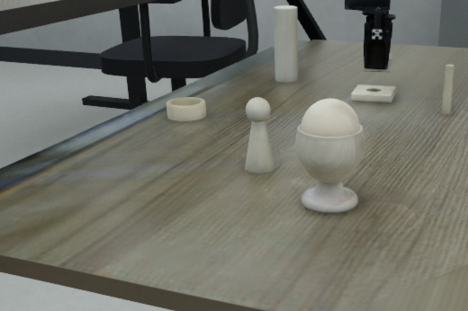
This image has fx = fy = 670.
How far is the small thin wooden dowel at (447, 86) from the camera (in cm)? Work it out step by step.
Real size ≈ 5.1 cm
Opposite edges: (445, 114), (450, 64)
Size in the image = √((450 − 445)² + (114 − 64)²) = 50 px
Depth = focal length × real size ÷ size in the image = 670 × 5.1 ÷ 50 = 68.3 cm
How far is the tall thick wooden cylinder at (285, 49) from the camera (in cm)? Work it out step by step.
Real size ≈ 9.2 cm
Opposite edges: (285, 5), (285, 82)
Size in the image = 82 − 5 = 77 px
Depth = focal length × real size ÷ size in the image = 670 × 9.2 ÷ 77 = 80.1 cm
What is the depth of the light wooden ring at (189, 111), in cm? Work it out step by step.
Real size ≈ 4.0 cm
Opposite edges: (166, 109), (205, 109)
Size in the image = 205 − 166 = 39 px
Depth = focal length × real size ÷ size in the image = 670 × 4.0 ÷ 39 = 68.7 cm
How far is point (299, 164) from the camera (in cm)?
57.2
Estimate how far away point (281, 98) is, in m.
0.774
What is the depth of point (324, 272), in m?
0.399
